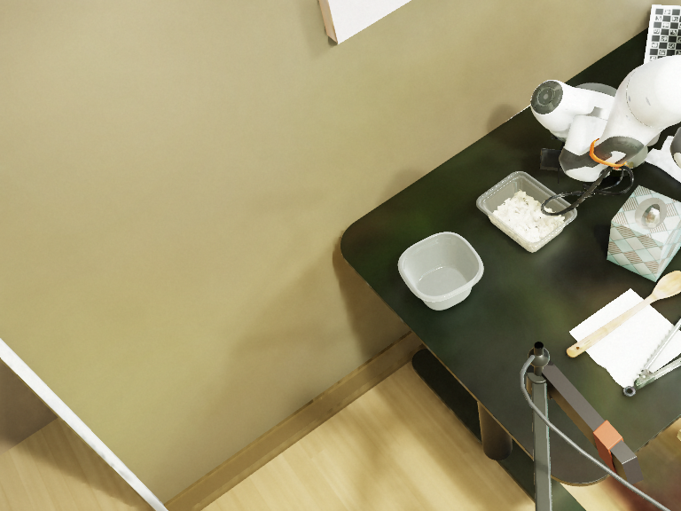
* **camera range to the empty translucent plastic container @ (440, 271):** 5.9 ft
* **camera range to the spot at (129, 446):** 6.5 ft
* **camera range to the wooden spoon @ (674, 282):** 5.5 ft
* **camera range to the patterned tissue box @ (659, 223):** 5.3 ft
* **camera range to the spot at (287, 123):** 5.4 ft
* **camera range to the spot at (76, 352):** 5.5 ft
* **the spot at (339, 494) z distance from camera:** 7.4 ft
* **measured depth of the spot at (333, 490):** 7.5 ft
